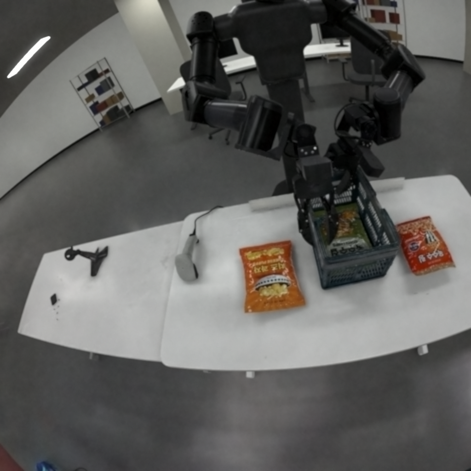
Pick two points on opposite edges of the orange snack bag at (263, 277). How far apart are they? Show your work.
Actual size ≈ 14.3 cm
Edges: (244, 280), (294, 273)
Size in the image = √((294 - 244)² + (280 - 273)²) = 50 px
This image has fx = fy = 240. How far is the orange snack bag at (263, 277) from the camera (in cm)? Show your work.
Depth = focal length × actual size / size in the image = 240 × 14.3 / 50 = 68.6 cm
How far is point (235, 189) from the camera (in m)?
2.157
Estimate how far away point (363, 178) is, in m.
0.609
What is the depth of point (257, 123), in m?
0.427
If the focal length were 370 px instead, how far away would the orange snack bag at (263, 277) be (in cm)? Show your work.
Depth = focal length × actual size / size in the image = 370 × 14.3 / 50 = 105.8 cm
